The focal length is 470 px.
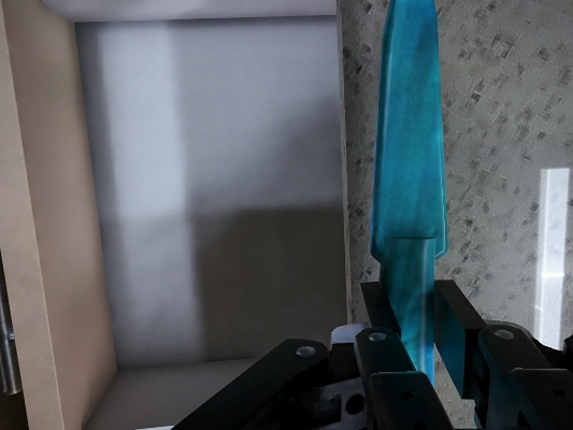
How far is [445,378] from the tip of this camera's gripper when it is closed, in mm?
86

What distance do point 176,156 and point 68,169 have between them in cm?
7.0

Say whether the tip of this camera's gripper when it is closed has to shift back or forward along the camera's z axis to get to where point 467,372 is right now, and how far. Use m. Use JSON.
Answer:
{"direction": "back", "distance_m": 0.036}

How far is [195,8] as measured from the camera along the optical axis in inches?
11.45

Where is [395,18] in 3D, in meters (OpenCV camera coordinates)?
(0.033, -0.059, 0.142)

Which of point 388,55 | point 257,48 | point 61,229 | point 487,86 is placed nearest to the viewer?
point 388,55

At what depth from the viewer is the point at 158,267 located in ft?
1.121

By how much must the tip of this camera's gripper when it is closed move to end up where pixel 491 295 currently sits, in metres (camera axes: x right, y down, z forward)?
(0.055, 0.006, 0.057)

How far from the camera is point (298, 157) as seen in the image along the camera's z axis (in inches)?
13.20

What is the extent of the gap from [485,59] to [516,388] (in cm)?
15.5

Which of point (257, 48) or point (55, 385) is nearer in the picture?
point (55, 385)

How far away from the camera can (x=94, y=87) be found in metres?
0.319

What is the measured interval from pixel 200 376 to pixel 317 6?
10.23 inches

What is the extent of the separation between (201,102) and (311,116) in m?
0.076

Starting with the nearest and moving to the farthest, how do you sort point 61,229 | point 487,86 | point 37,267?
point 487,86
point 37,267
point 61,229

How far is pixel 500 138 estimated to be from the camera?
0.684ft

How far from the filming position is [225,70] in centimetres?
32.3

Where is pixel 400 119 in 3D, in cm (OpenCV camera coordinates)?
(3.5, -3.0, 14.6)

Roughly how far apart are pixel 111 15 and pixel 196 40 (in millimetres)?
53

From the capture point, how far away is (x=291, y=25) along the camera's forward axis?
32.1 cm

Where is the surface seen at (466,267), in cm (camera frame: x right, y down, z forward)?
(8.3, 2.4, 21.8)

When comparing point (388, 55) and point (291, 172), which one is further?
point (291, 172)

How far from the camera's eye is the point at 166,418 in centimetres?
28.6

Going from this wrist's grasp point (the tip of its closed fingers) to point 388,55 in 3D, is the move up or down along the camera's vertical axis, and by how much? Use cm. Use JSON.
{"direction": "up", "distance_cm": 8.1}

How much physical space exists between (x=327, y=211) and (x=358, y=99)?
0.475 feet

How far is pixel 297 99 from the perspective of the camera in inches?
12.95

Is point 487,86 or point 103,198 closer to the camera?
point 487,86
